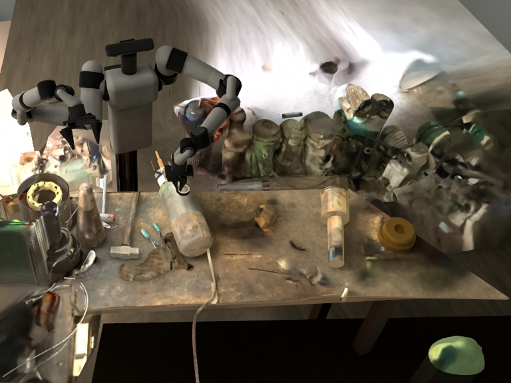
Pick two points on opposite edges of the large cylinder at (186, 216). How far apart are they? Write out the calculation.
Actual size ≈ 12.9 cm
Edges: (169, 222), (201, 211)
Size in the image = √((201 − 169)² + (222 − 211)²) = 34 px
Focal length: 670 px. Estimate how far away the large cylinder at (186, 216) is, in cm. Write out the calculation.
Distance = focal length × actual size ÷ size in the image = 670 × 12.9 ÷ 34 = 254.2 cm
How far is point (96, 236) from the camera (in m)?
2.481
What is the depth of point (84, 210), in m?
2.361
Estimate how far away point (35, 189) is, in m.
2.492
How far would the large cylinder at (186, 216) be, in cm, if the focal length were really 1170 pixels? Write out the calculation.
Distance = focal length × actual size ÷ size in the image = 1170 × 12.9 ÷ 34 = 443.9 cm
